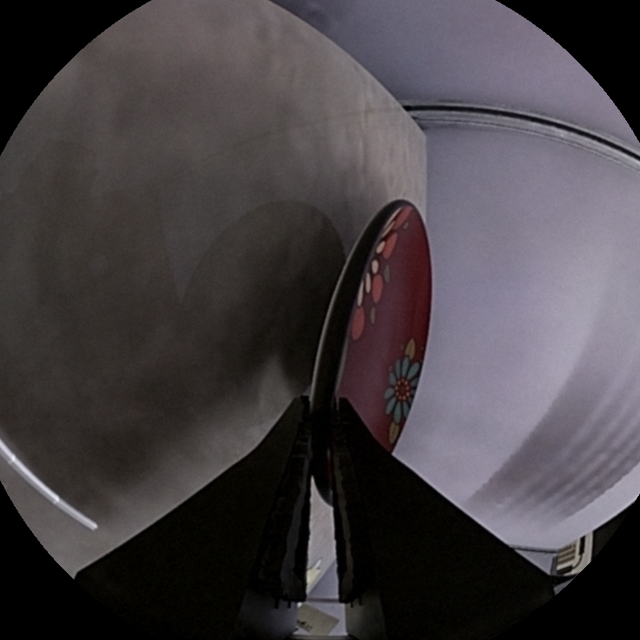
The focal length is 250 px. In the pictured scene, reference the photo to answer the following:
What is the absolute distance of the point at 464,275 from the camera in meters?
0.329

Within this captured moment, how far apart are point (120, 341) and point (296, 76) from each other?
0.110 metres

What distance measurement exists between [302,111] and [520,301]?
380mm

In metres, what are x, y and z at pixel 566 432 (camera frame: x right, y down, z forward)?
(0.500, 0.231, 0.289)

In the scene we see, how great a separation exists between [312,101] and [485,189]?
0.306m

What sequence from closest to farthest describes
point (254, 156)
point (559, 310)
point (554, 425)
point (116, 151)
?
point (116, 151) → point (254, 156) → point (559, 310) → point (554, 425)

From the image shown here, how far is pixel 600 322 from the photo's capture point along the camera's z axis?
20.8 centimetres

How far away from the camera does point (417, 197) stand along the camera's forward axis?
0.800ft

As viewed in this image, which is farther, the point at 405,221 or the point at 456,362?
the point at 456,362

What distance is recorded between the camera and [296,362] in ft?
0.375

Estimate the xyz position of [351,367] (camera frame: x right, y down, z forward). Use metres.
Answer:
(0.014, 0.020, 0.105)

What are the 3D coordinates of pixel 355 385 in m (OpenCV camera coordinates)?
(0.016, 0.030, 0.112)

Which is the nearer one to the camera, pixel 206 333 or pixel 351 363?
pixel 206 333

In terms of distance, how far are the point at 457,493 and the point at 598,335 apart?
576mm

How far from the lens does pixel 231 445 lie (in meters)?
0.088

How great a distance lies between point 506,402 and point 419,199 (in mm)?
392

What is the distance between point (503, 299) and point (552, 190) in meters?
0.182

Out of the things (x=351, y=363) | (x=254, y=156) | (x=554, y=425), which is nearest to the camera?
(x=254, y=156)

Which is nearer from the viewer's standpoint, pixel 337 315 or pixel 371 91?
pixel 337 315

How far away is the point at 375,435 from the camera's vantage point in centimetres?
14.6

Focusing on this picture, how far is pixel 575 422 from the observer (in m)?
0.273

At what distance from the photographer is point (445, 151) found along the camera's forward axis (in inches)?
10.36

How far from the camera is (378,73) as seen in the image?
16.9 cm
